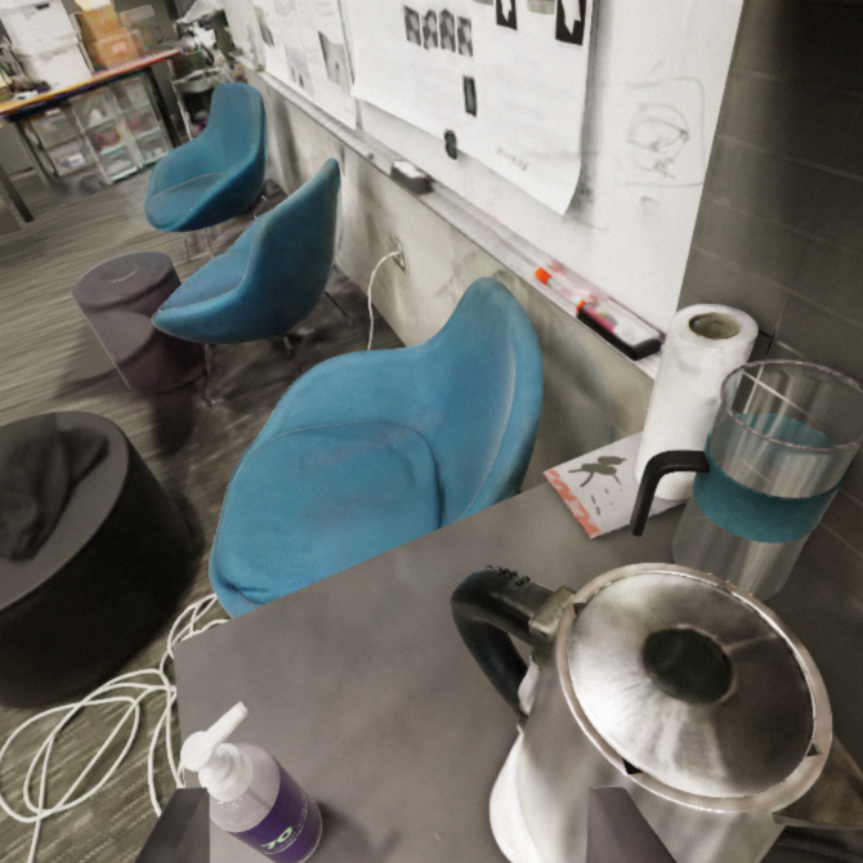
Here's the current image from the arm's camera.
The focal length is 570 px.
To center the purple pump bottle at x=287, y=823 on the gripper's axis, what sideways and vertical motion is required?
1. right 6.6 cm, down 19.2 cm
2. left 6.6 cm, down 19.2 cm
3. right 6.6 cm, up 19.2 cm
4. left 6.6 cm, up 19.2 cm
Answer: 2
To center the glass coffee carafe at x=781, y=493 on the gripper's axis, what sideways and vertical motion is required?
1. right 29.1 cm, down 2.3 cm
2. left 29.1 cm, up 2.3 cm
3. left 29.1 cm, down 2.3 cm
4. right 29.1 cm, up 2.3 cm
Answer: 4
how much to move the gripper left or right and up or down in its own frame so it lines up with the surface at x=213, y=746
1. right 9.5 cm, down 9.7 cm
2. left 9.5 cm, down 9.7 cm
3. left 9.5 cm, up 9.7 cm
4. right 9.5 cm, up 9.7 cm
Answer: 2
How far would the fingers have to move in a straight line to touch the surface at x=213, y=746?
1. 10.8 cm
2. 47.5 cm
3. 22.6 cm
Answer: 3
